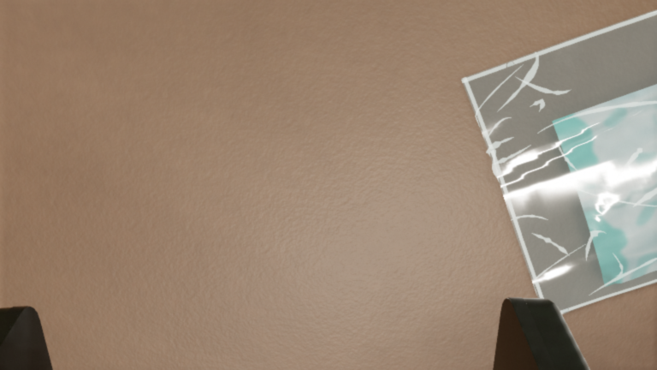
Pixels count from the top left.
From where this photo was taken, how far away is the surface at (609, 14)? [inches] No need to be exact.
8in
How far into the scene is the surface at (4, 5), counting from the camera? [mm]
213mm
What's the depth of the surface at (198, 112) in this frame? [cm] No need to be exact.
22cm
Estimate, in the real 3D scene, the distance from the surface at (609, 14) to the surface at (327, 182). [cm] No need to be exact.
10cm
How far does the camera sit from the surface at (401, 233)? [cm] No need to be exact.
24cm
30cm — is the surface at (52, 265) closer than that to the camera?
yes
